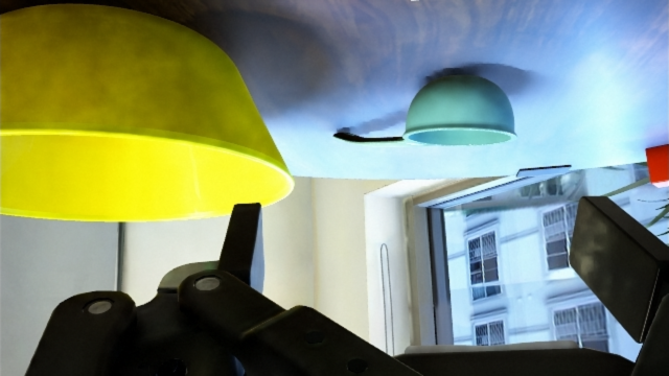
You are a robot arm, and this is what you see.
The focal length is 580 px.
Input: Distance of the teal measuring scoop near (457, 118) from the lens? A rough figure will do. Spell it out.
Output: thirty centimetres
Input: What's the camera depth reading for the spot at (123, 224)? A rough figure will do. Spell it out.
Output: one hundred fifty-six centimetres
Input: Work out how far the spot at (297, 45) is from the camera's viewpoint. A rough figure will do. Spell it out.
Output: twenty-nine centimetres
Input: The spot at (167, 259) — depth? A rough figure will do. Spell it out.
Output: one hundred sixty-one centimetres
